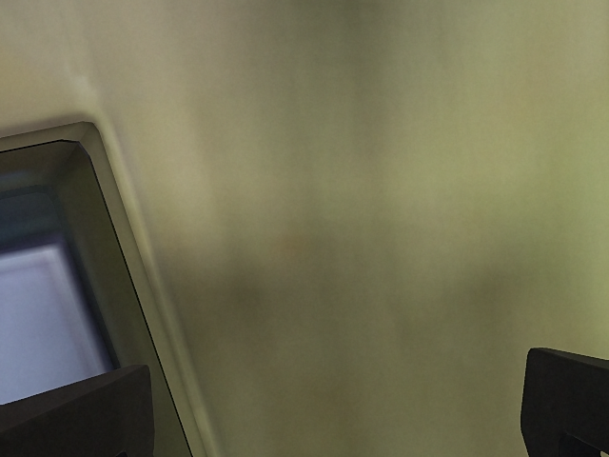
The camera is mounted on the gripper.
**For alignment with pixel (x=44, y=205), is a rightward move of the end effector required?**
nope

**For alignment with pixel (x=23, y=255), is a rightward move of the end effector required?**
nope

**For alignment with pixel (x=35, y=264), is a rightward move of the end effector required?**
nope

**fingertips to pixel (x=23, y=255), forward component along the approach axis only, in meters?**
0.024 m

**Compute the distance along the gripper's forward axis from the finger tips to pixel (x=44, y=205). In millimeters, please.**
24 mm

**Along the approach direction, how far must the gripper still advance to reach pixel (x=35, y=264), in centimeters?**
2.4 cm

